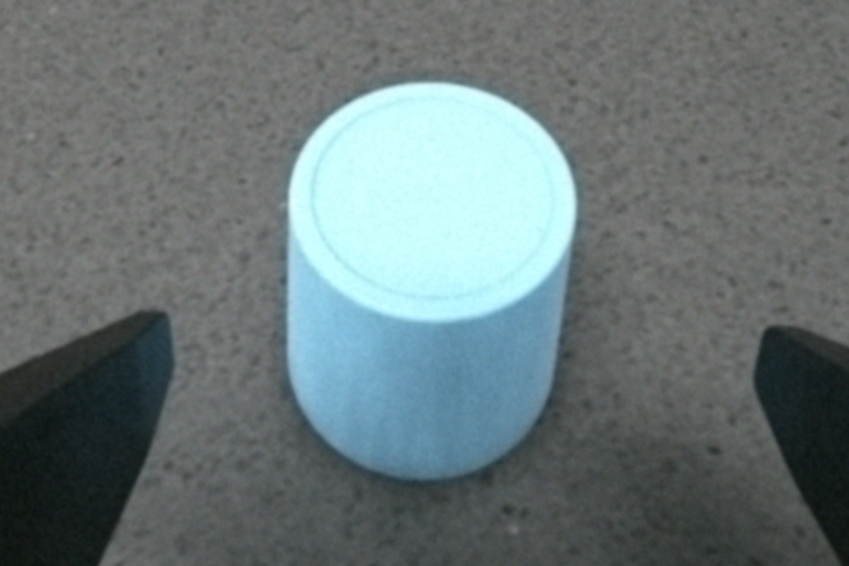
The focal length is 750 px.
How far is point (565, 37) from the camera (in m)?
0.273
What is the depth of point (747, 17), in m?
0.275
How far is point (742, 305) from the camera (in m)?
0.216
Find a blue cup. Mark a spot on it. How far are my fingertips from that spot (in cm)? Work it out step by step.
Where the fingertips would meet: pixel (459, 353), depth: about 11.2 cm
Blue cup: pixel (412, 285), depth: about 13.5 cm
Ahead = object depth - fingertip depth = 13.5 - 11.2 = 2.3 cm
Right of the fingertips: about -0.5 cm
Down from the fingertips: about -0.8 cm
Straight-line distance = sqrt(ahead^2 + right^2 + down^2) = sqrt(2.3^2 + (-0.5)^2 + (-0.8)^2) = 2.5 cm
